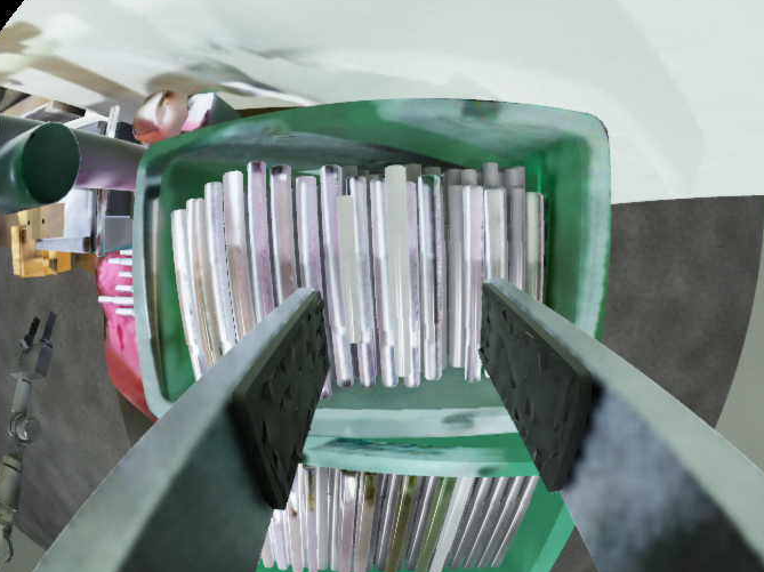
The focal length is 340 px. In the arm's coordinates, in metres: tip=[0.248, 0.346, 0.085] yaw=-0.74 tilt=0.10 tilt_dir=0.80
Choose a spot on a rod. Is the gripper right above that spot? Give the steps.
Rod: pixel (433, 317)
Where the gripper would land: (397, 278)
Error right in the image ≈ 0.020 m
Error up in the image ≈ -0.026 m
Image right, in the arm's axes = (cos(yaw), sin(yaw)) = (cos(-0.74), sin(-0.74)) = (0.738, -0.674)
Image up, in the arm's axes = (-sin(yaw), cos(yaw)) = (0.674, 0.738)
Move = error right × image right + error up × image up = 0.020 × (0.738, -0.674) + (-0.026) × (0.674, 0.738) = (-0.003, -0.033) m
Goal = tip + move = (0.248, 0.346) + (-0.003, -0.033) = (0.245, 0.313) m
Length of the move = √((-0.003)² + (-0.033)²) = 0.033 m
Lined up (within 0.02 m)? 0.033 ≥ 0.02, so no
